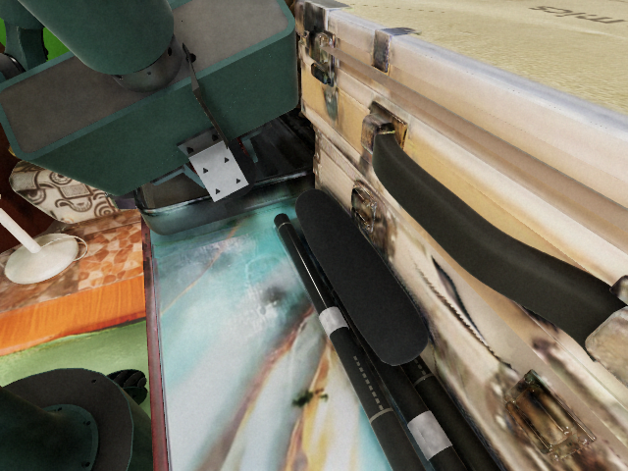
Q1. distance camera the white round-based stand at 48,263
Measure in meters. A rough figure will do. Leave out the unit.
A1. 1.41

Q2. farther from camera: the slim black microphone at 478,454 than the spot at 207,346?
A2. no

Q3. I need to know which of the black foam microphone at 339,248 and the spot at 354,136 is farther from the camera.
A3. black foam microphone at 339,248

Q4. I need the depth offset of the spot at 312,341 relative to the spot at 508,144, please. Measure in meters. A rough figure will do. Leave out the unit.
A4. 0.19

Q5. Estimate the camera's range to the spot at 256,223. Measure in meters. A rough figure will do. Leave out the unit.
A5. 0.46

